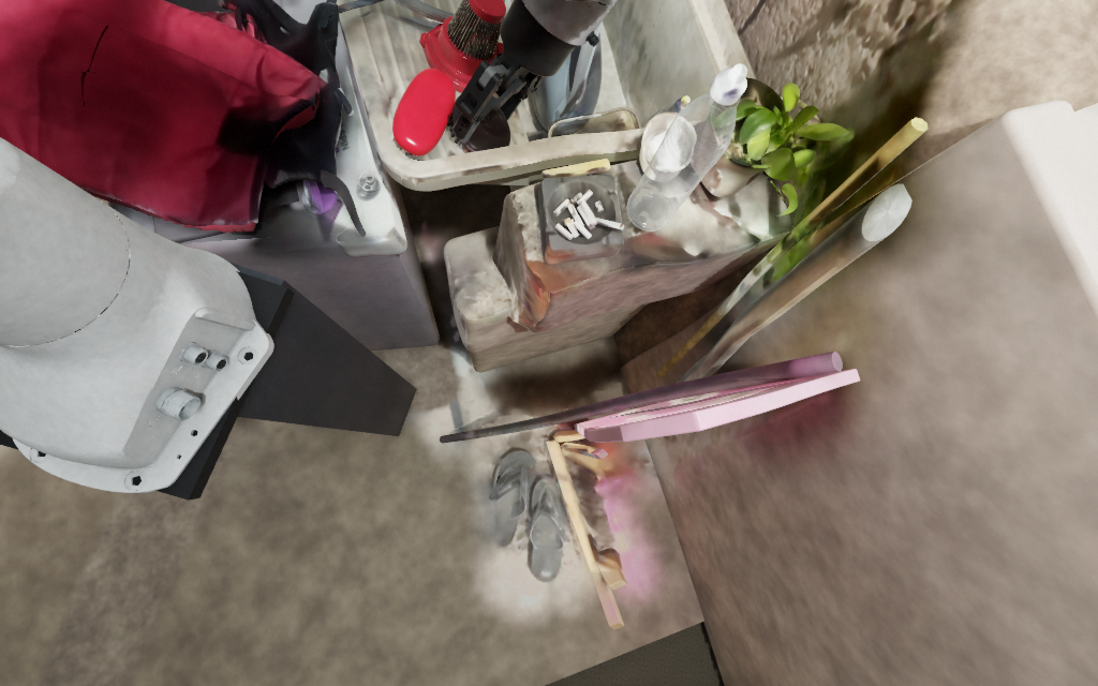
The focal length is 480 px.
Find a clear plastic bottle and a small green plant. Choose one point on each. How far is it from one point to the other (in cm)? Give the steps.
Clear plastic bottle: pixel (652, 208), depth ~ 54.3 cm
Small green plant: pixel (771, 119), depth ~ 51.0 cm
Gap across the image ~ 14.7 cm
Depth gap = 54.3 - 51.0 = 3.3 cm
Straight-line distance = sqrt(gap across the image**2 + depth gap**2) = sqrt(14.7**2 + 3.3**2) = 15.1 cm
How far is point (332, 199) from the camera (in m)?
0.621
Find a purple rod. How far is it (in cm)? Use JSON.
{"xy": [775, 374], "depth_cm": 52.6}
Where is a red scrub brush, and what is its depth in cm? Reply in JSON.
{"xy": [424, 120], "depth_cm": 55.1}
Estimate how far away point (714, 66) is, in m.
0.659
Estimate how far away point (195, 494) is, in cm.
42.0
